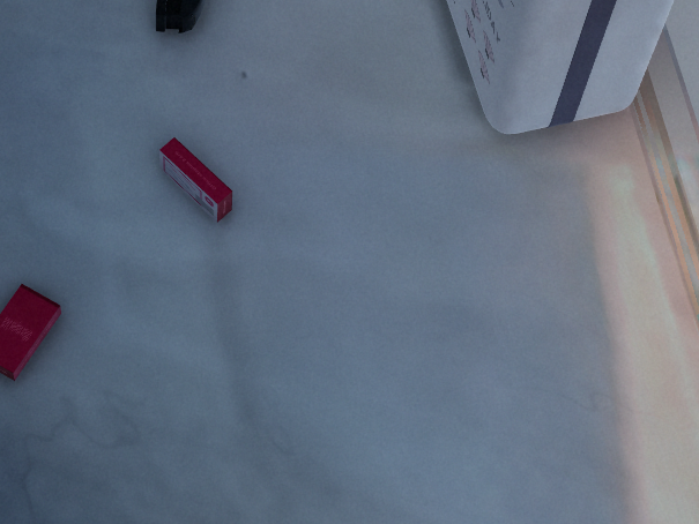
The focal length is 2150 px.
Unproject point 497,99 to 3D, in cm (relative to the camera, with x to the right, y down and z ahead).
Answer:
(11.8, -12.9, 171.5)

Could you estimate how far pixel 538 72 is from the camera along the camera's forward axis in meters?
1.655

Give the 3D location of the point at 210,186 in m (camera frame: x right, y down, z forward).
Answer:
(-0.110, -0.060, 1.702)

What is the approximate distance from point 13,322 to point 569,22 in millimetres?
484

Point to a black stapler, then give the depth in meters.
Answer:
(176, 10), 1.773 meters

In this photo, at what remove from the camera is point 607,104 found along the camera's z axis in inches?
68.61

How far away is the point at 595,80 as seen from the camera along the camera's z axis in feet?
5.562

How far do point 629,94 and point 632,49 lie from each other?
80 millimetres

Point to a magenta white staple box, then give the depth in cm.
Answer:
(196, 179), 170.4 cm

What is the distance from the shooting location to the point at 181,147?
1714mm

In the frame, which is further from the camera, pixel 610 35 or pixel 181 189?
pixel 181 189

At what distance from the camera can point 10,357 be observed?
1652 mm

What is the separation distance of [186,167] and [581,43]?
328 millimetres

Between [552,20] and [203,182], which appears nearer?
[552,20]

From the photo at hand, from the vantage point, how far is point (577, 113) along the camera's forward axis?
174.3cm

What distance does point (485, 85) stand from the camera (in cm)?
173.9

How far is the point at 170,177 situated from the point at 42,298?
0.492 ft

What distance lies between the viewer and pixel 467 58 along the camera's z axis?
177.8 centimetres
